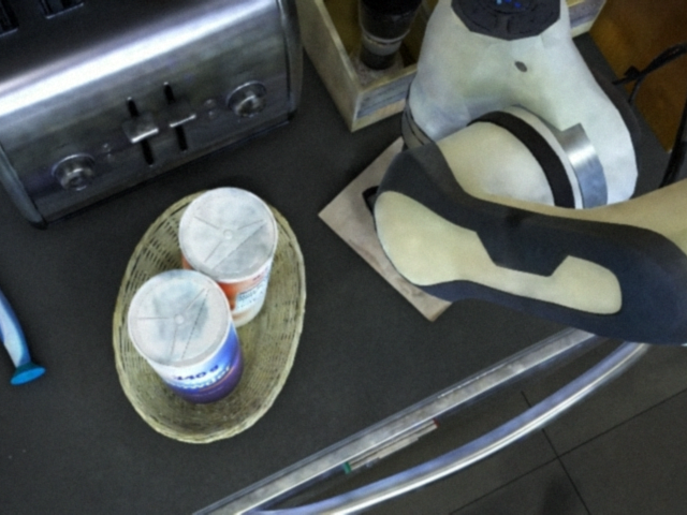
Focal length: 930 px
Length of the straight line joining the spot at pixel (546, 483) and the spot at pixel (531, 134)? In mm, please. 1275
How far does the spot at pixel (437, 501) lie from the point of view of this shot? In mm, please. 1697
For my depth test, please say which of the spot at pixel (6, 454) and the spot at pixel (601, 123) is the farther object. spot at pixel (6, 454)
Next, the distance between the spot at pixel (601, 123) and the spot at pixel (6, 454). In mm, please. 592
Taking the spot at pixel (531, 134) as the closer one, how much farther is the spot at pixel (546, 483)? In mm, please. 1147
